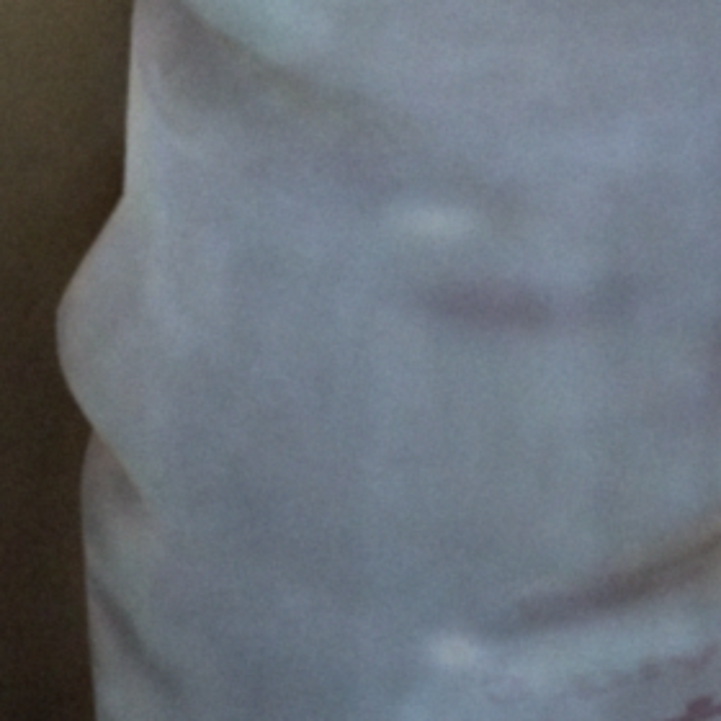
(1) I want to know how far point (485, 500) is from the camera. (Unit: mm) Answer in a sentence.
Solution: From the viewpoint of this photo, point (485, 500) is 451 mm away.
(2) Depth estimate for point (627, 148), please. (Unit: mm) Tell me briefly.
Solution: Measured from the camera, point (627, 148) is 419 mm away.
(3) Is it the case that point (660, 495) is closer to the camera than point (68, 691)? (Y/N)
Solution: Y
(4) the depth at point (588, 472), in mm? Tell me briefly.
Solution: Judging by eye, point (588, 472) is 446 mm from the camera.
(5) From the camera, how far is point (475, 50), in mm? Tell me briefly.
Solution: The distance from the camera to point (475, 50) is 417 mm.
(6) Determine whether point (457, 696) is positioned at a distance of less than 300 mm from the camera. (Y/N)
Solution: N
